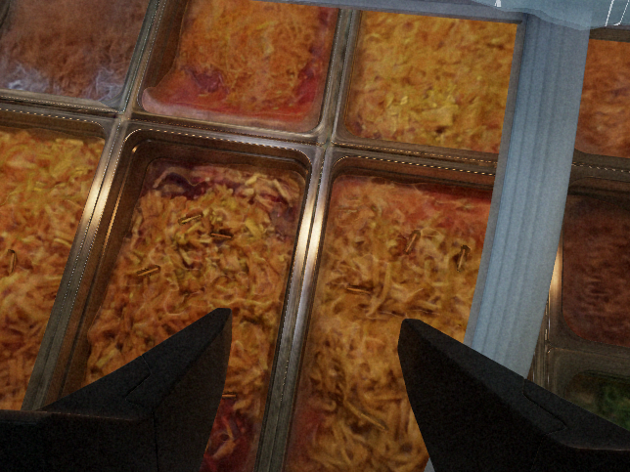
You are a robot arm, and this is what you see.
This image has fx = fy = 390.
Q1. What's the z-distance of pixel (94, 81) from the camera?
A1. 67.6 centimeters.

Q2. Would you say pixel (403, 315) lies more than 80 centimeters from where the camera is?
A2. no

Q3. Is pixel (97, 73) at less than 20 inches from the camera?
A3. no

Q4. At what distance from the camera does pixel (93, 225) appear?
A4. It's about 55.9 centimeters away.

